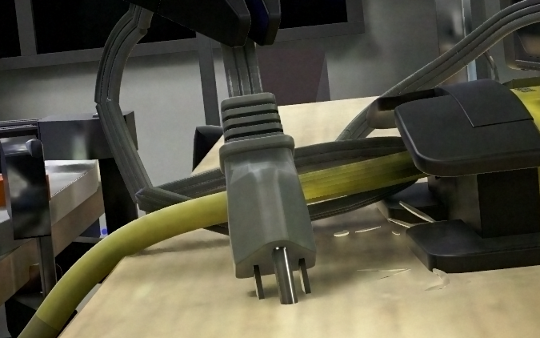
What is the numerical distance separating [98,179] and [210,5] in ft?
1.827

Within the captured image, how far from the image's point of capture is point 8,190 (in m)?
0.708

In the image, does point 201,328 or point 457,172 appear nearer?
point 201,328

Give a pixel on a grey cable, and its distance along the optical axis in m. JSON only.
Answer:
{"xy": [105, 78], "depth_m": 0.578}

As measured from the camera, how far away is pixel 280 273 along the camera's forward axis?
1.455 feet

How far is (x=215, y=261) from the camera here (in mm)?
526

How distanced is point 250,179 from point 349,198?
12.4 cm

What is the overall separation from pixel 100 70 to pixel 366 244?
118 millimetres

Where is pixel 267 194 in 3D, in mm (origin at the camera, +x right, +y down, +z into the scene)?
(-1, 7, 449)

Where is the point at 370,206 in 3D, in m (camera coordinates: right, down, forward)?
(0.037, 0.014, 0.619)

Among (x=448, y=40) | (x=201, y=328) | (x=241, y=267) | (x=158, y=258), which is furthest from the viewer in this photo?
(x=448, y=40)

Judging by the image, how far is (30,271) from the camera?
75.8cm

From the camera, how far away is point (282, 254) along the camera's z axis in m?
0.446

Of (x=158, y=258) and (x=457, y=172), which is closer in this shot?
(x=457, y=172)

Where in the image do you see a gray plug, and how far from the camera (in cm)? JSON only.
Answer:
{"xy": [278, 247], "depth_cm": 44.7}

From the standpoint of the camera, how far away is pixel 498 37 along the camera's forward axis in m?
0.689

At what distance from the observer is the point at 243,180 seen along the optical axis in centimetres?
45.7

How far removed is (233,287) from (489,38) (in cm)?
26.0

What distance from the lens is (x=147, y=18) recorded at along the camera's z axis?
557 mm
